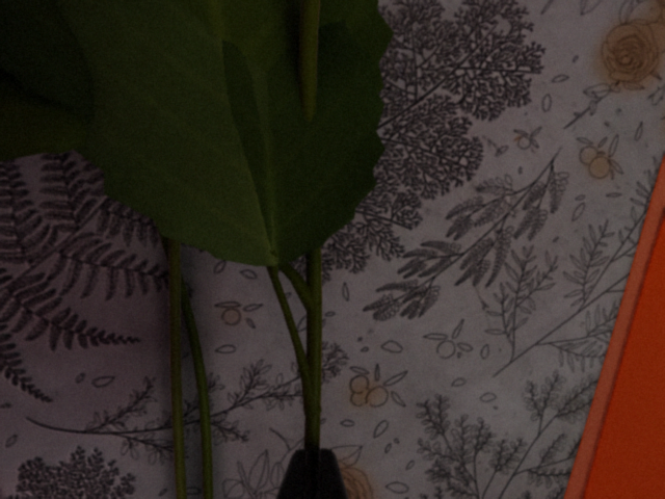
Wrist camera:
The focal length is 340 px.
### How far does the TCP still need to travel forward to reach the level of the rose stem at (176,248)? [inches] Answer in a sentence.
The approach-axis offset between the TCP and the rose stem at (176,248) is 2.5 in.

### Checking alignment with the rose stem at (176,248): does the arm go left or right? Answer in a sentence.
To reach the rose stem at (176,248), the hand has to go left.

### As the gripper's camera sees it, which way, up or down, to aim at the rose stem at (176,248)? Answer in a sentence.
To face the rose stem at (176,248) head-on, the arm should shift in its camera frame up.

